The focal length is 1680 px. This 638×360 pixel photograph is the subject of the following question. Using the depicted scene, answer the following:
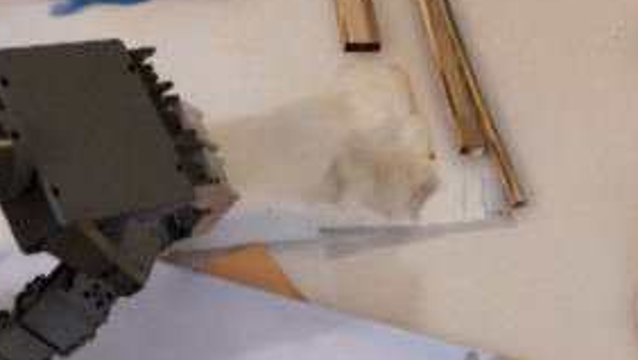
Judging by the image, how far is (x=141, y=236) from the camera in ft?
2.637

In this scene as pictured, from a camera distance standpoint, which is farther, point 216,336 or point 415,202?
point 415,202

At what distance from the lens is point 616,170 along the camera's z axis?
111.2 centimetres

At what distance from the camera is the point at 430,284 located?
3.392ft

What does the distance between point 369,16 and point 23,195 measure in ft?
1.237

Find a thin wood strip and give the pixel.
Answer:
[471,143]

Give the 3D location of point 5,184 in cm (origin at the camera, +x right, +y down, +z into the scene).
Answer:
(-14.5, 0.2, 77.5)

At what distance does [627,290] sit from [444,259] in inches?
4.62

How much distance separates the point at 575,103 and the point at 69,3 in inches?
13.61

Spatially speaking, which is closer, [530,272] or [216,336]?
[216,336]

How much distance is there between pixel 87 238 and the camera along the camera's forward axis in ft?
2.553

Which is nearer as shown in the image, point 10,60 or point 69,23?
point 10,60

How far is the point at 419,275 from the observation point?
1.037 meters

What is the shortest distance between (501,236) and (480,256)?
0.073ft

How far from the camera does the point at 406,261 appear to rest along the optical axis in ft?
3.414

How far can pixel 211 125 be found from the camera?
1.049 meters

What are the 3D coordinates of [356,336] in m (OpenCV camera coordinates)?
(0.022, 0.090, 0.972)

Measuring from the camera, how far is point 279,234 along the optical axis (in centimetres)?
103.1
